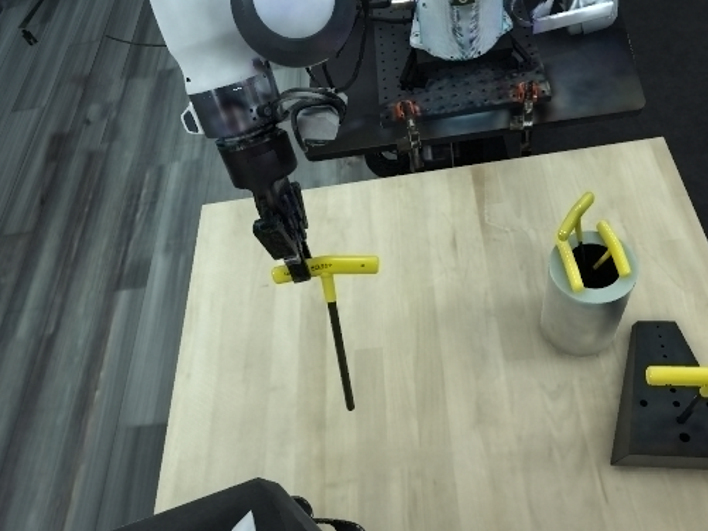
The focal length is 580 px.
Say the depth of the surface at x=534, y=496.

69.3cm

Which has the larger distance to the camera, the yellow handled hex key at x=358, y=267 or the surface at x=621, y=223?

the surface at x=621, y=223

I need to know if the surface at x=656, y=430 is closer than 31cm to the camera. Answer yes or no.

no

Work out how far the yellow handled hex key at x=358, y=267 is from the surface at x=534, y=496.

35.5cm

Is the distance from the camera to the surface at x=608, y=218 smaller than the distance from the camera to the surface at x=293, y=30? Answer yes or no.

no

How far does the surface at x=267, y=393 lie from the point of view of this shot?

84.3cm

